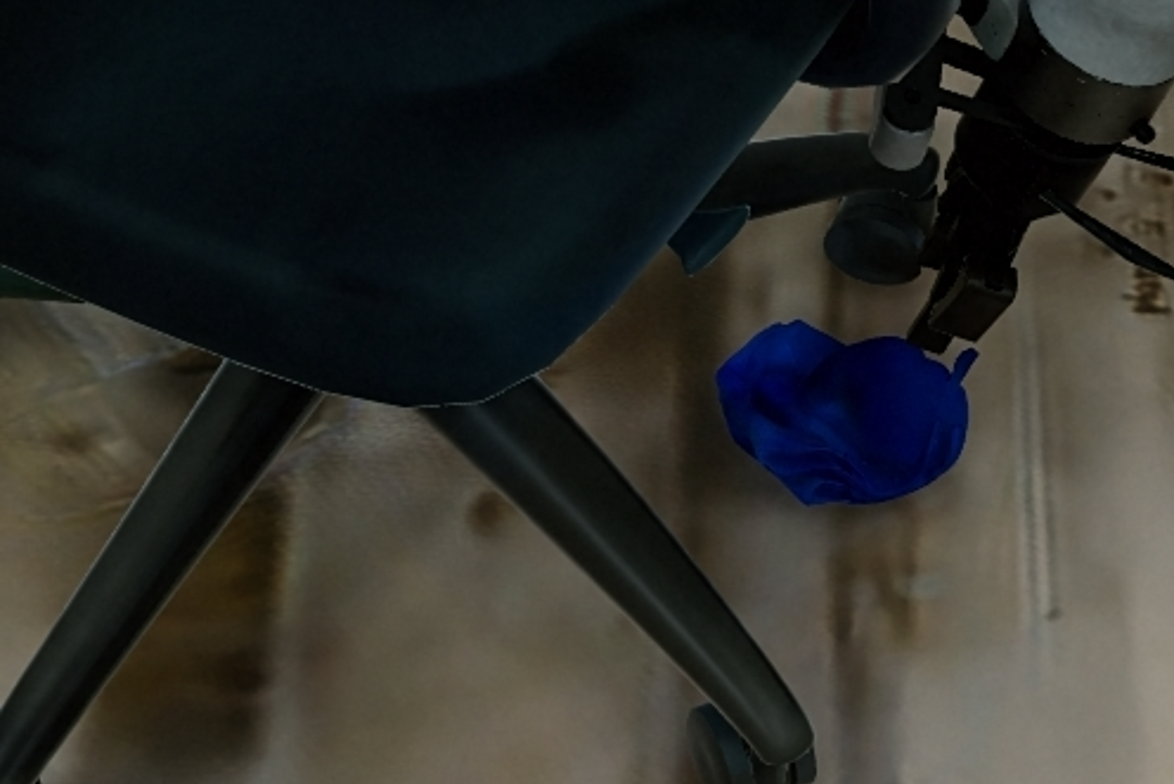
How much jaw opening does the blue cloth require, in feet? Leave out the unit. Answer: 0.3
Could you tell me how long the blue cloth is in the real world, in feet? Leave out the unit. Answer: 0.4
